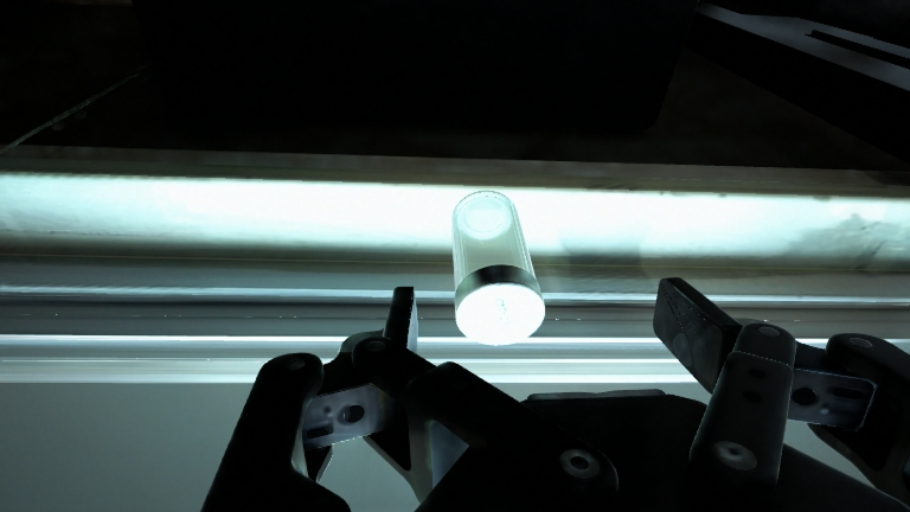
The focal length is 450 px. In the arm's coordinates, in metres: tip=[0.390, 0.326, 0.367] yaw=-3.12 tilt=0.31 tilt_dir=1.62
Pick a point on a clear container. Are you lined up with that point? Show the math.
Clear container: at (481, 225)
Spot straight below the gripper: (469, 68)
Offset right in the picture ≈ -0.010 m (as if seen from straight overhead; perspective puts the point's pixel right of the landing spot)
Offset up in the picture ≈ -0.020 m
Picture right, in the arm's axes = (cos(yaw), sin(yaw)) = (cos(-3.12), sin(-3.12)) = (-1.000, -0.022)
Picture up, in the arm's axes = (-sin(yaw), cos(yaw)) = (0.022, -1.000)
Move = offset right × picture right + offset up × picture up = -0.010 × (-1.000, -0.022) + (-0.020) × (0.022, -1.000) = (0.010, 0.020) m
New position = tip + move = (0.390, 0.326) + (0.010, 0.020) = (0.400, 0.346) m
Distance to move = √(0.010² + 0.020²) = 0.022 m
Lined up (within 0.02 m)? 0.022 ≥ 0.02, so no
